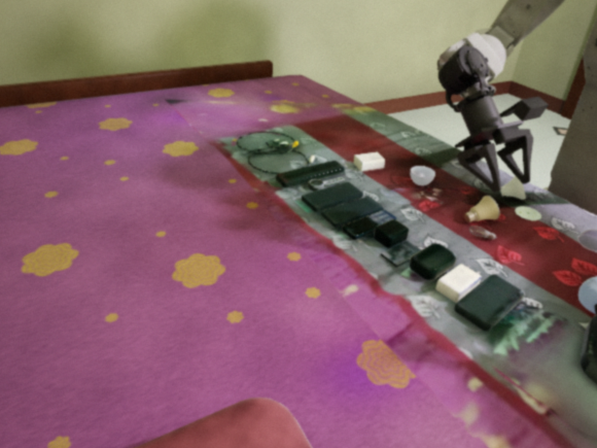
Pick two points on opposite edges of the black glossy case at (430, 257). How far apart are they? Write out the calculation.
Physical size: about 5.8 cm
Endpoints: (424, 248), (441, 274)
Size in pixels = sqrt((441 - 424)^2 + (274 - 248)^2) = 31 px
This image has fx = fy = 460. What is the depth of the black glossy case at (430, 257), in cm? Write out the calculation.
Depth = focal length * physical size / size in pixels = 460 * 5.8 / 31 = 86.1 cm
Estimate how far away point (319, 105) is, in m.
1.538
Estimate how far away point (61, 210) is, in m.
0.947
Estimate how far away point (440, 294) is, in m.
0.800
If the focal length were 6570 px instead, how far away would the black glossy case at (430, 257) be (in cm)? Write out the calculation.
Depth = focal length * physical size / size in pixels = 6570 * 5.8 / 31 = 1229.2 cm
